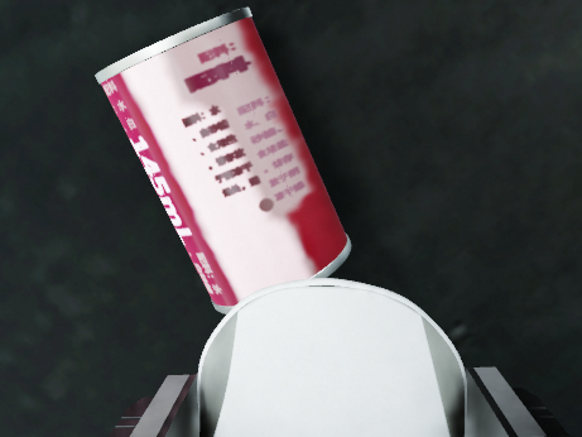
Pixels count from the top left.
pixel (224, 417) depth (from camera): 12.8 cm
distance from the red drink can at (220, 169) to pixel (178, 56): 3.5 cm
pixel (178, 56) vs pixel (431, 342) nearer: pixel (431, 342)
direct distance pixel (224, 417)–pixel (254, 42): 11.7 cm
depth diff the red drink can at (220, 169) - pixel (333, 288): 5.7 cm
depth of pixel (254, 42): 19.8 cm
